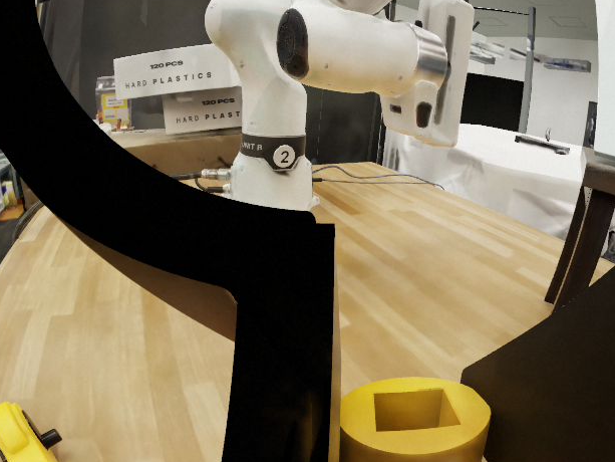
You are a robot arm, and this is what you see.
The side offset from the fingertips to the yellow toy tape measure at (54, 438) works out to 18.5 cm to the left.
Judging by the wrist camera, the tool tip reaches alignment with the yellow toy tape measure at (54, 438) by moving down.
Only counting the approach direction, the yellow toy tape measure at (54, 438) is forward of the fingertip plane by 5.0 cm.
